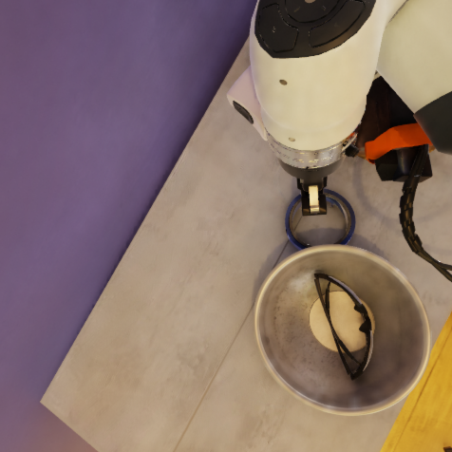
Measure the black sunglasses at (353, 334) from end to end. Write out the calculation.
True span: about 11.2 cm
Endpoints: (334, 278), (365, 368)
Apparent span = sqrt((365 - 334)^2 + (368 - 278)^2) = 95 px
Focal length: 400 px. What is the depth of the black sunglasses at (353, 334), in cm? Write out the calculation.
Distance = focal length * true span / apparent span = 400 * 11.2 / 95 = 47.2 cm
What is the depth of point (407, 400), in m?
1.158
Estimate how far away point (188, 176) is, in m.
0.669
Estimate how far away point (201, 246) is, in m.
0.636
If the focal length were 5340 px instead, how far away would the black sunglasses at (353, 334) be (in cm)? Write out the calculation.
Distance = focal length * true span / apparent span = 5340 * 11.2 / 95 = 629.6 cm
